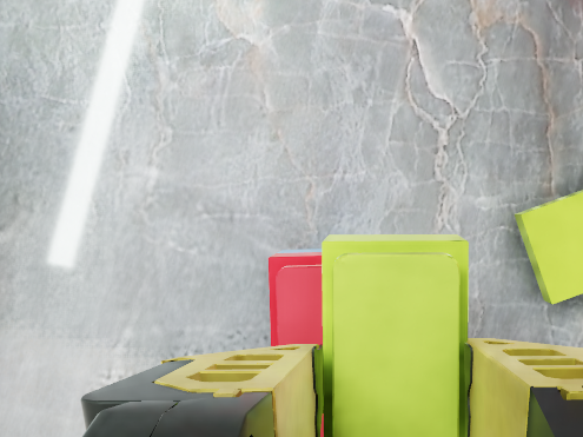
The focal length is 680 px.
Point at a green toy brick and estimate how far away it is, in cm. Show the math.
Pixel: (382, 317)
Opposite edges: (322, 344), (463, 344)
Size in the image = 463 - 322 = 141 px
Physical size ≈ 3.0 cm
Depth = focal length × physical size / size in the image = 680 × 3.0 / 141 = 14.5 cm
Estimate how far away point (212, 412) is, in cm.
8.1
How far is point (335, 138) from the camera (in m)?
0.234
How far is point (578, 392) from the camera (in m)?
0.091
